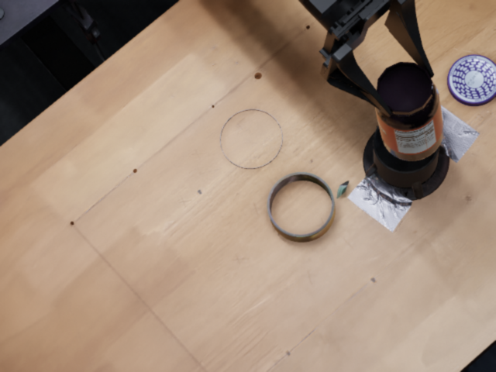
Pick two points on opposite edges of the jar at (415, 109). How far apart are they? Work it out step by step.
Physical span ≈ 7.0 cm
Edge pixels: (376, 116), (440, 106)
Span in the image = sqrt((440 - 376)^2 + (116 - 106)^2) = 65 px
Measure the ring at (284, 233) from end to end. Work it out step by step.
Physical span ≈ 8.6 cm
Edge pixels: (290, 173), (312, 240)
Span in the image = sqrt((312 - 290)^2 + (240 - 173)^2) = 71 px
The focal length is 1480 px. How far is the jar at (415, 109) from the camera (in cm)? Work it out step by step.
Depth = focal length * physical span / span in the image = 1480 * 7.0 / 65 = 159.4 cm
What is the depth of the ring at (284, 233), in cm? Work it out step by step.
Depth = focal length * physical span / span in the image = 1480 * 8.6 / 71 = 179.3 cm
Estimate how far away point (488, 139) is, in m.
1.820
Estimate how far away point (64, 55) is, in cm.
275.2
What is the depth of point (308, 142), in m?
1.844
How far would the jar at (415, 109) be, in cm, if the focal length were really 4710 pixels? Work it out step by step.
Depth = focal length * physical span / span in the image = 4710 * 7.0 / 65 = 507.2 cm
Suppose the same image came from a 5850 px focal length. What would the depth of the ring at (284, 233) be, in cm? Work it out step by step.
Depth = focal length * physical span / span in the image = 5850 * 8.6 / 71 = 708.6 cm
